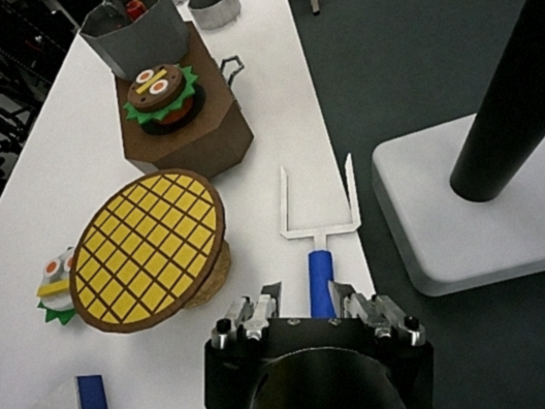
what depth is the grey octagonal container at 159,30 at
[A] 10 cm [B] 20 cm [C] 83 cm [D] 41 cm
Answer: [D]
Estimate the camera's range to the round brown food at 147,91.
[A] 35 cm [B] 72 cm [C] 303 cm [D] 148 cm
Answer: [A]
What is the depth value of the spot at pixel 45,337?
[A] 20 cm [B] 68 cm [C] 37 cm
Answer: [C]
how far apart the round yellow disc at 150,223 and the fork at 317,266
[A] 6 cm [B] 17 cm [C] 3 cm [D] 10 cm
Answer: [B]
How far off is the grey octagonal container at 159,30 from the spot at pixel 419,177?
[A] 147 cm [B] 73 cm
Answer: [B]
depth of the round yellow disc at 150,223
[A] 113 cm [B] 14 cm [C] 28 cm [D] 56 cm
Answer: [C]
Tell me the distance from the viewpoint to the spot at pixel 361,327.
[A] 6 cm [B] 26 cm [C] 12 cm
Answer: [C]
